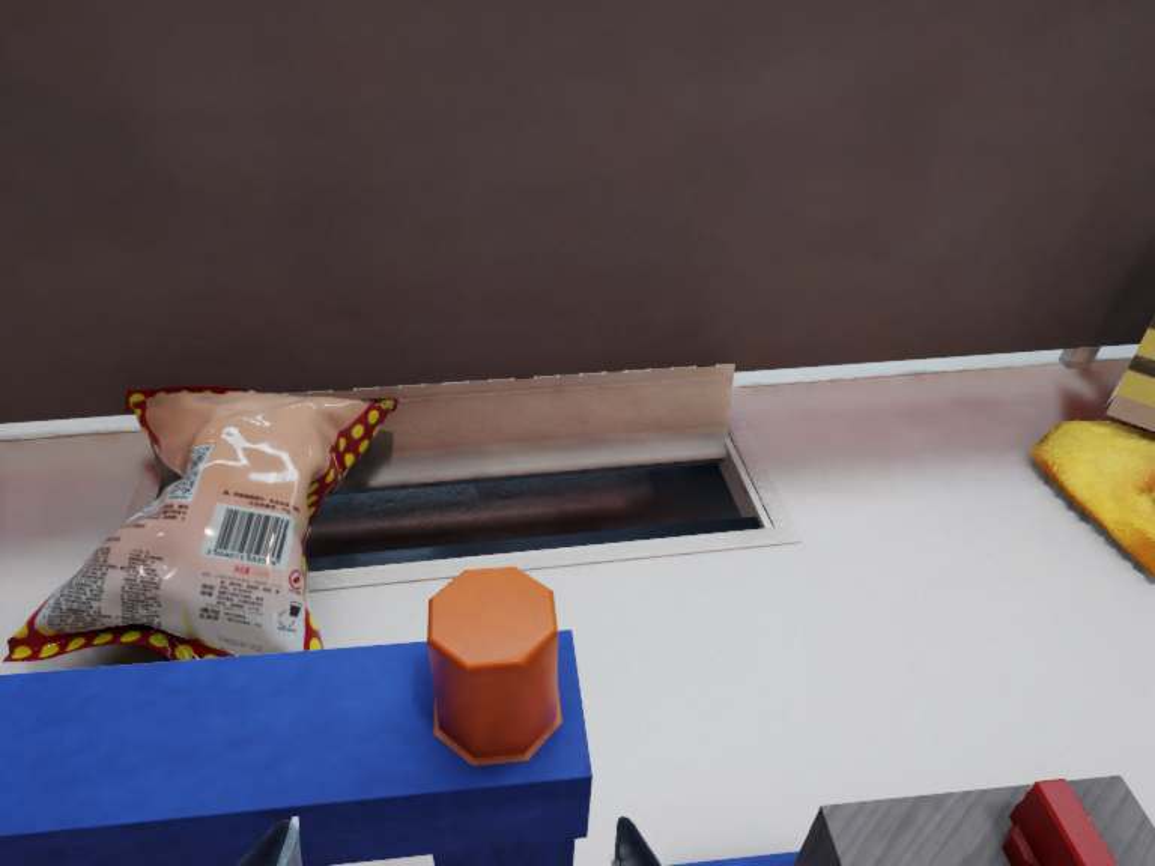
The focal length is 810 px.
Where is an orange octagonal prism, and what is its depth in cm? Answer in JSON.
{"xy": [498, 695], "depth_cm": 12.3}
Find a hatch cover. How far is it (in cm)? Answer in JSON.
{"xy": [587, 433], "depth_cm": 54.3}
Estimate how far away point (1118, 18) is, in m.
0.464
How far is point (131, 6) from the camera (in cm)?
38.1
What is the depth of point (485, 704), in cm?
12.4
